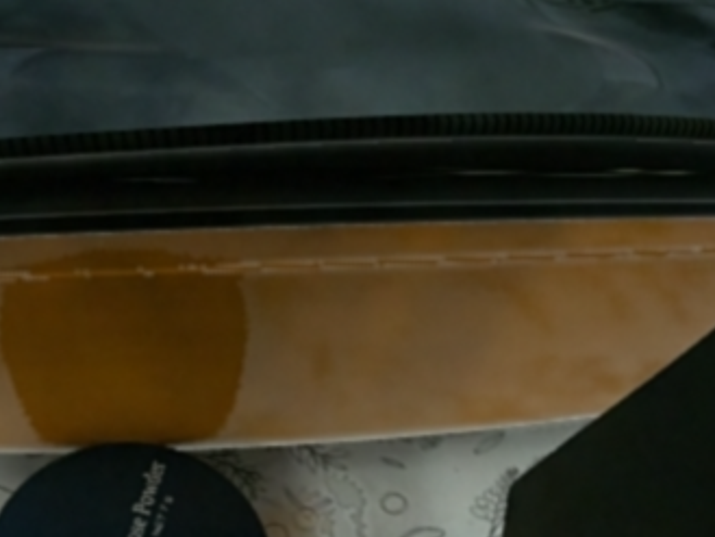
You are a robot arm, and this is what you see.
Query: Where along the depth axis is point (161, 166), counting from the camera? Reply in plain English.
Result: Estimated at 92 mm.
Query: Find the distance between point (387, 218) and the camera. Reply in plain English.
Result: The camera is 107 mm from point (387, 218).
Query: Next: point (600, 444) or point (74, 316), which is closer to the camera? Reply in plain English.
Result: The nearer one is point (600, 444).
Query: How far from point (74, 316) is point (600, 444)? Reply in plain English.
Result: About 85 mm apart.
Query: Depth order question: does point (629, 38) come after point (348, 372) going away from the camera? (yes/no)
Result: Yes
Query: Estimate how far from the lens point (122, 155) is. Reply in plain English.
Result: 88 mm.
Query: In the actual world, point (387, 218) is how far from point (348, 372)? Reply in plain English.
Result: Roughly 51 mm.
